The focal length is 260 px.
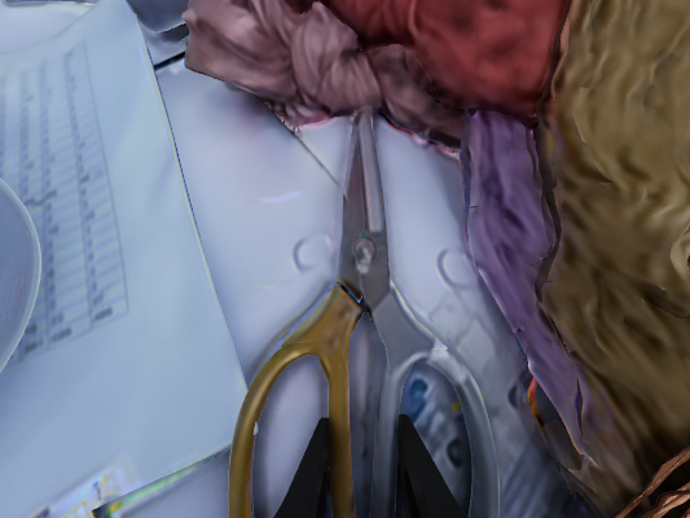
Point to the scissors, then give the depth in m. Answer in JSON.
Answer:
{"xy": [365, 262], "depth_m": 0.117}

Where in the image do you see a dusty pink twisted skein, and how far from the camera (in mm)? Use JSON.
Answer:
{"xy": [303, 56], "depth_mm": 129}

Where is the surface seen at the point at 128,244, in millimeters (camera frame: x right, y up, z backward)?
(-109, 8, -134)

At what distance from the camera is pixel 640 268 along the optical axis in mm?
75

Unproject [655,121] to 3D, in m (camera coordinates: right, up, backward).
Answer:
(0.099, 0.044, -0.077)

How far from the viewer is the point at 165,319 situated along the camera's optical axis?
11.8 cm

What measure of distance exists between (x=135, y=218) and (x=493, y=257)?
0.595ft

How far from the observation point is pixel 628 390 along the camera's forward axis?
7.8 centimetres

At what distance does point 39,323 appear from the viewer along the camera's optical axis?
4.95 inches

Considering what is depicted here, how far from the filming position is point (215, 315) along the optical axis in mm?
113

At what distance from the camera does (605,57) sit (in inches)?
3.19

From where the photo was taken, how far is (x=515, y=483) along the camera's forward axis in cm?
9.7

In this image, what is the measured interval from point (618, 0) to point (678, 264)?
0.085 metres

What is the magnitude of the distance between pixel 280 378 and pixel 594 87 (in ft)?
0.530

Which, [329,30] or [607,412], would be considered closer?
[607,412]

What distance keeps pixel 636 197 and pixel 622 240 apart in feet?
0.044

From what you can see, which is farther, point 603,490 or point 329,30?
point 329,30

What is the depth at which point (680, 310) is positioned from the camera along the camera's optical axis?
7.0 centimetres

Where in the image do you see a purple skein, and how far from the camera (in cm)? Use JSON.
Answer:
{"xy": [492, 170], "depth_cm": 11.8}

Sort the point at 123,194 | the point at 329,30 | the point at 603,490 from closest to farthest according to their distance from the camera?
the point at 603,490, the point at 329,30, the point at 123,194
